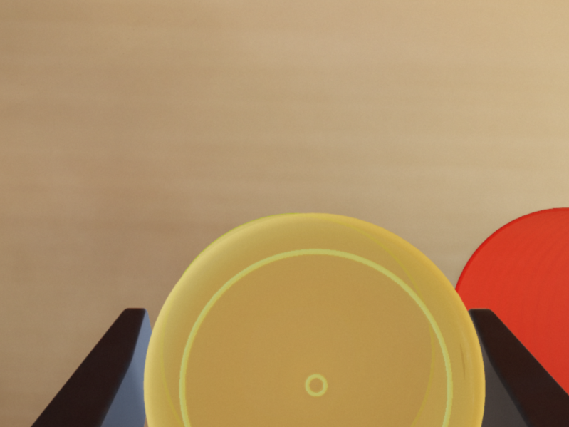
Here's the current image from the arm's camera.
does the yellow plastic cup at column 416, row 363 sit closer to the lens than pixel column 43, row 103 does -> yes
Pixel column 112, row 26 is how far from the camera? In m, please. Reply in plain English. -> Estimated at 0.222 meters.
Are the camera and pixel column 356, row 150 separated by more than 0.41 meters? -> no
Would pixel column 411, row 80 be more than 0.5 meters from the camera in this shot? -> no
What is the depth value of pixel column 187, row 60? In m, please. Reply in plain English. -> Approximately 0.221 meters.
